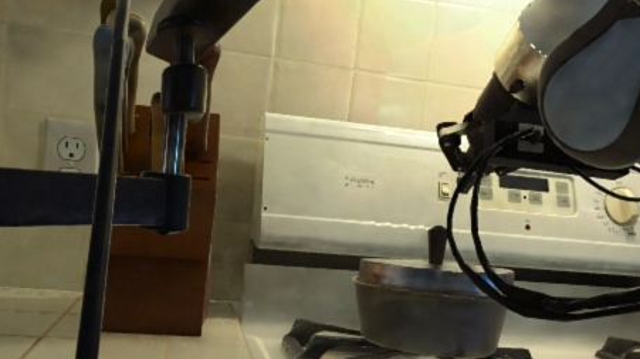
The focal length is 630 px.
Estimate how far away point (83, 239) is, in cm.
82.6
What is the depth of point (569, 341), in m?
0.853
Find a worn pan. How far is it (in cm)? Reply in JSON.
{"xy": [426, 331], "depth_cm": 57.4}
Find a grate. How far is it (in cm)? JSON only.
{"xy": [320, 345], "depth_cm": 62.2}
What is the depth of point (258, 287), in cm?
77.2
